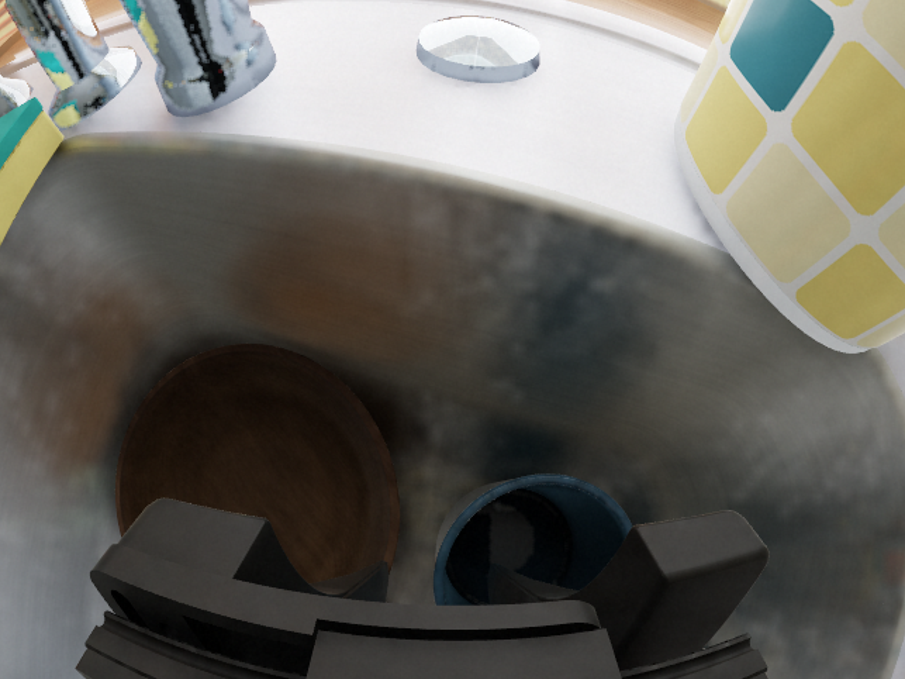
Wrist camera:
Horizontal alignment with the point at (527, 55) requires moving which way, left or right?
Right
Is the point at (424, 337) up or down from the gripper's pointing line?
Up
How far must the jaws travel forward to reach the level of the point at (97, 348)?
Approx. 6.0 cm
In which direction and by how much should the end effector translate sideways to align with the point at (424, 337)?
Left by 0.6 cm
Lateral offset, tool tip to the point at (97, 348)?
Left by 19.7 cm
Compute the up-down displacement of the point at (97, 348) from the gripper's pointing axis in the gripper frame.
Up by 6.7 cm
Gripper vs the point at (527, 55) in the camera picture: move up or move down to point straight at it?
Up
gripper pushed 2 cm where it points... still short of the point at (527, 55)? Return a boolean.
False
